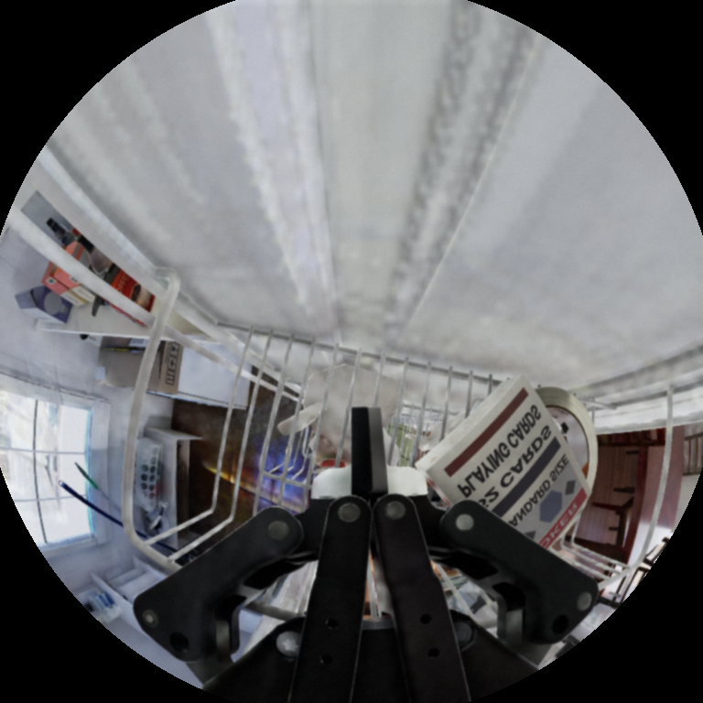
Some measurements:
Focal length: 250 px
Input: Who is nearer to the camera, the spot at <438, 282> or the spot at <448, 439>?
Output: spot at <438, 282>
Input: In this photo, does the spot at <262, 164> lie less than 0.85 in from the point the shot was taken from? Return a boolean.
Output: False
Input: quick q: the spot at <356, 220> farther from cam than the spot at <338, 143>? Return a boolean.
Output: True
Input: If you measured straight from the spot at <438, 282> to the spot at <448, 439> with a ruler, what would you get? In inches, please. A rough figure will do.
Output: 3
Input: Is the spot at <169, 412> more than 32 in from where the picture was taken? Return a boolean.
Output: True
